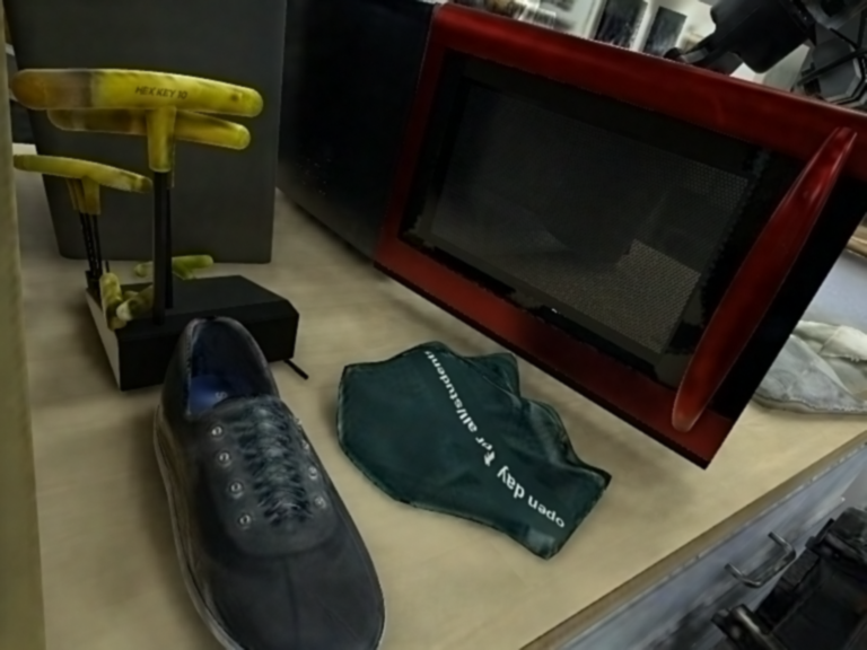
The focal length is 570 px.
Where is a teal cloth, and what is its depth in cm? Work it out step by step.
Position in the image: (437, 435)
Opposite edges: (339, 381), (607, 487)
Apparent span = sqrt((607 - 339)**2 + (487 - 381)**2) = 288 px
True span ~ 20.8 cm
Depth = focal length * true span / apparent span = 570 * 20.8 / 288 = 41.2 cm
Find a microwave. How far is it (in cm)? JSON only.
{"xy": [660, 240], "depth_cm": 43.9}
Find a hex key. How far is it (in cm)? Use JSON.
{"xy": [120, 177], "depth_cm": 41.8}
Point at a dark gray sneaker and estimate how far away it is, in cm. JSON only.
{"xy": [242, 465], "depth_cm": 27.8}
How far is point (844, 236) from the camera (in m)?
0.369
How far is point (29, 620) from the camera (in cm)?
19.5
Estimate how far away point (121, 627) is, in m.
0.263
